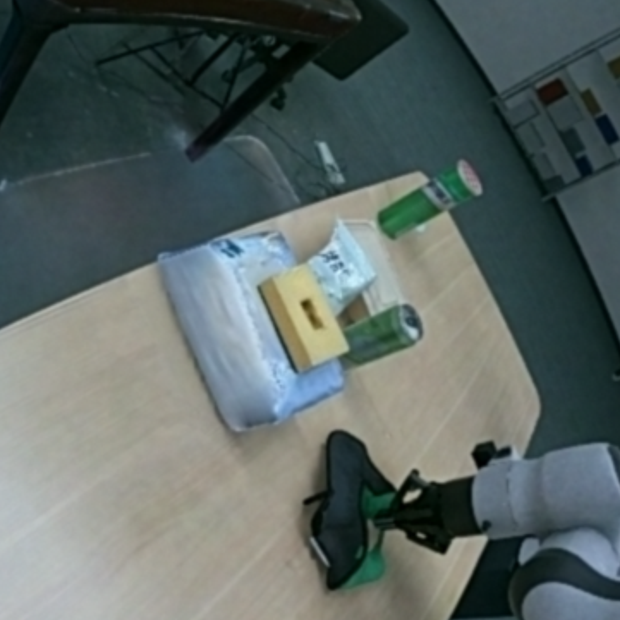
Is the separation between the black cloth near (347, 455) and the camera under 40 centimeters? no
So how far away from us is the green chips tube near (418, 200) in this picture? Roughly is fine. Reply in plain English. 99 centimeters, roughly.
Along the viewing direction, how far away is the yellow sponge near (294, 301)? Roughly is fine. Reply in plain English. I'd say 57 centimeters.
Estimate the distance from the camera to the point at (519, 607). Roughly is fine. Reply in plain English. Roughly 45 centimeters.
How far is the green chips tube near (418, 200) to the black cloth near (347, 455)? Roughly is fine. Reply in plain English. About 51 centimeters, straight-line.
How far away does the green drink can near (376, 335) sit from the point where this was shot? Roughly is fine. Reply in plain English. Somewhere near 71 centimeters.
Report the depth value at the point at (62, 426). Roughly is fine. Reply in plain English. Depth: 48 centimeters.
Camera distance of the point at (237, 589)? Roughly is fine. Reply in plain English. Looks like 54 centimeters.
